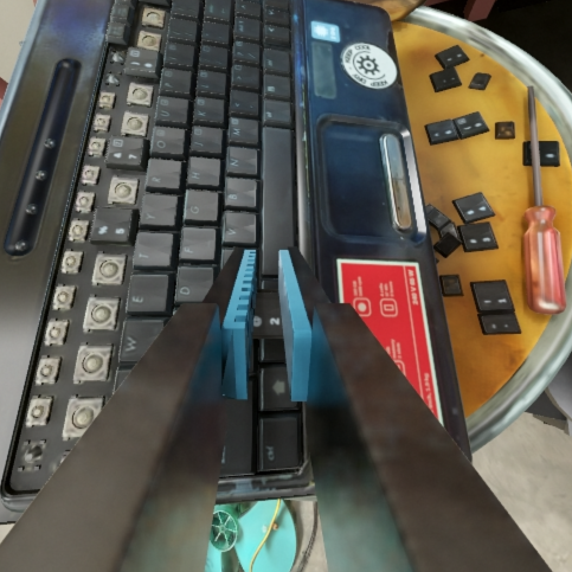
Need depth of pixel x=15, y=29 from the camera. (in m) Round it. 0.84 m.
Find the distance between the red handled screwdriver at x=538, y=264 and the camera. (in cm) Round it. About 14 cm from the camera.
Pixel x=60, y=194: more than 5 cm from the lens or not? yep
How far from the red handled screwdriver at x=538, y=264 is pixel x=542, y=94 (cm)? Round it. Somewhere around 12 cm.
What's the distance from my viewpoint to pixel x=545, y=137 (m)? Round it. Looks like 0.16 m.
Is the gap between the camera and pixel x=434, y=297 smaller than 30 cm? yep
